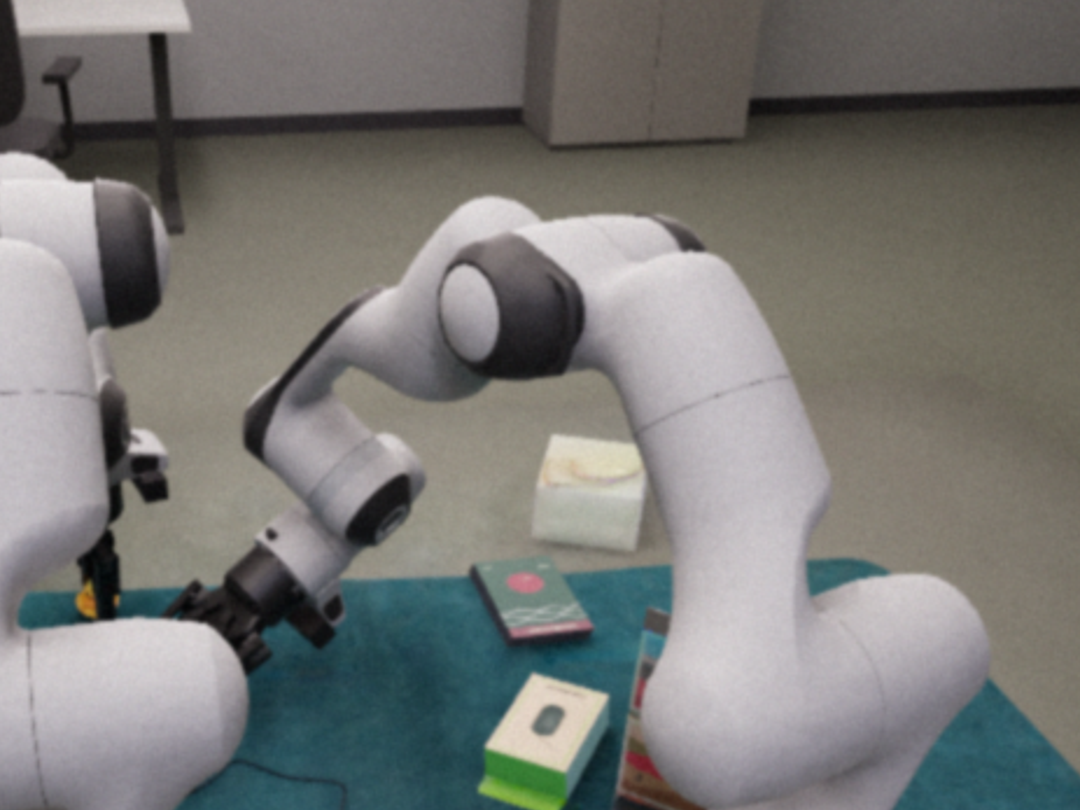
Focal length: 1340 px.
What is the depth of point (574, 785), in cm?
129.5
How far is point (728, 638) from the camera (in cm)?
81.6
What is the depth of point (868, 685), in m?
0.823
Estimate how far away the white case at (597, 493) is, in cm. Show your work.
Physical size ≈ 24.0 cm
Endpoints: (536, 485), (643, 499)
Apparent size = √((643 - 536)² + (499 - 485)²) = 108 px
Distance from the camera = focal length × physical size / apparent size = 1340 × 24.0 / 108 = 297.8 cm
